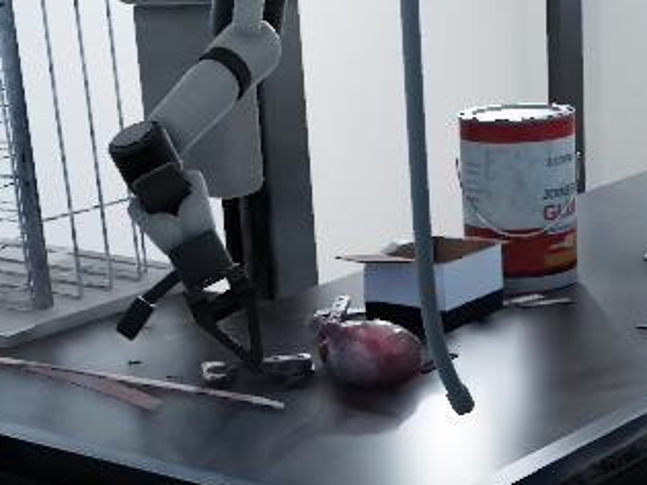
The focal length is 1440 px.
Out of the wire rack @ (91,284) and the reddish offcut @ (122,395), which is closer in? The reddish offcut.
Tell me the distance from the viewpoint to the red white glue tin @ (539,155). 1.72 metres.
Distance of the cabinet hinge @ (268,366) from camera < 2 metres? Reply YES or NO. YES.
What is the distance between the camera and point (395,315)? 1.66 metres.
